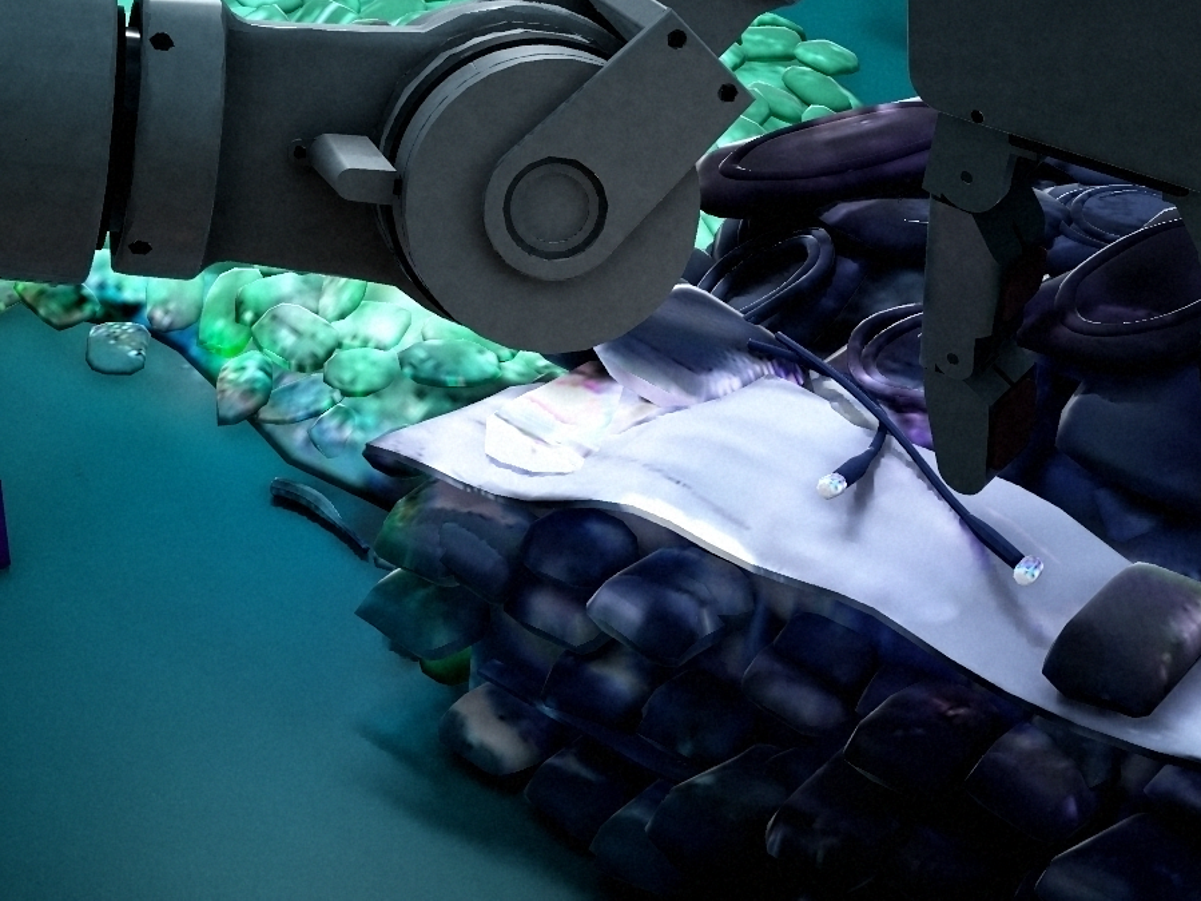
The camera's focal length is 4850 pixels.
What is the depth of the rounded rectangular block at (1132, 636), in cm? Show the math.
Real size ≈ 4.8 cm
Edge pixels: (1090, 598), (1180, 681)
Size in pixels = √((1180 - 1090)² + (681 - 598)²) = 122 px
Distance from the camera = focal length · real size / size in pixels = 4850 · 4.8 / 122 = 190.8 cm
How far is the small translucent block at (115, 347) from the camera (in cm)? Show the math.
Real size ≈ 2.9 cm
Edge pixels: (86, 345), (146, 351)
Size in pixels = √((146 - 86)² + (351 - 345)²) = 60 px
Distance from the camera = focal length · real size / size in pixels = 4850 · 2.9 / 60 = 234.4 cm
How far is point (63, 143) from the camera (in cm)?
136.0
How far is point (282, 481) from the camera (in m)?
2.170
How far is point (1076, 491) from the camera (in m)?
1.928
